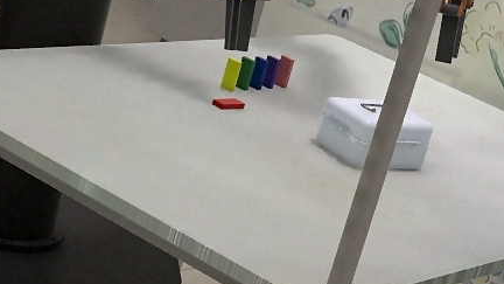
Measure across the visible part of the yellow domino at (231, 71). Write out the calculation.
Actual size ≈ 4.2 cm
Opposite edges: (226, 89), (235, 59)
Size in pixels = √((235 − 226)² + (89 − 59)²) = 31 px
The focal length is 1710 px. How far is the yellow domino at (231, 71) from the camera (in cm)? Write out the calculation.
Distance from the camera = focal length × actual size / size in pixels = 1710 × 4.2 / 31 = 231.7 cm
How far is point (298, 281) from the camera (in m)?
1.72
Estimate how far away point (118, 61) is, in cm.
228.1
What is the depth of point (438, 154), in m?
2.29
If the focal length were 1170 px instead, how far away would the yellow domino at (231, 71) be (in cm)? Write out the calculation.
Distance from the camera = focal length × actual size / size in pixels = 1170 × 4.2 / 31 = 158.5 cm
